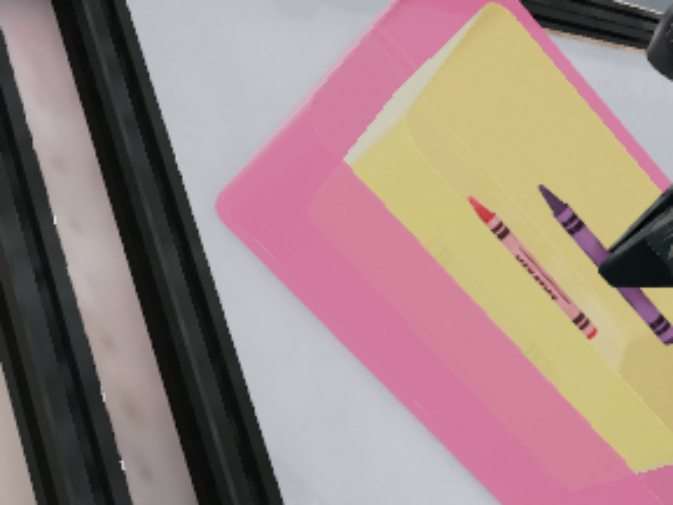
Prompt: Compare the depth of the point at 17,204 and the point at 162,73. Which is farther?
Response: point at 162,73

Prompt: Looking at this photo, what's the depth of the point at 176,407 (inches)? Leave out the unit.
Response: 15.1

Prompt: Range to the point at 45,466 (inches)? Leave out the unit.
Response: 13.5

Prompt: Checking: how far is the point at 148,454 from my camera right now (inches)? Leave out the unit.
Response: 14.9

